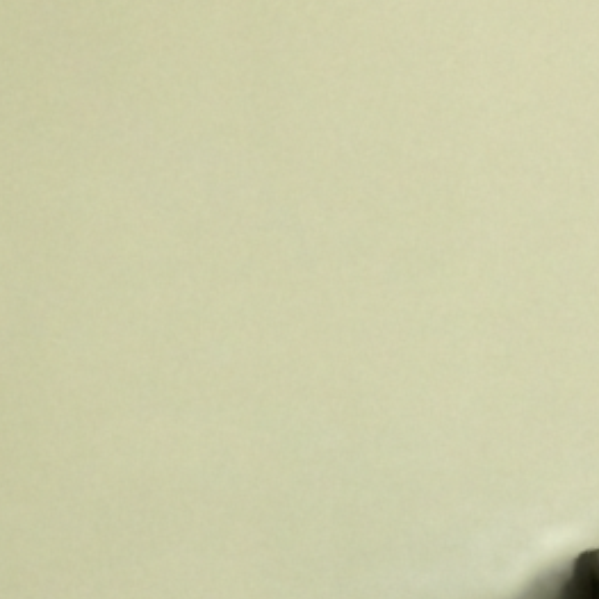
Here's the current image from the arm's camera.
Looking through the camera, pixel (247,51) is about 127 millimeters away.
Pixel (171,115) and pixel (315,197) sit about 15 millimeters from each other.
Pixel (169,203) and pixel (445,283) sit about 27 millimeters from each other.
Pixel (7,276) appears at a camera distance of 128 millimeters.
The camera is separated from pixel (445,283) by 134 millimeters.
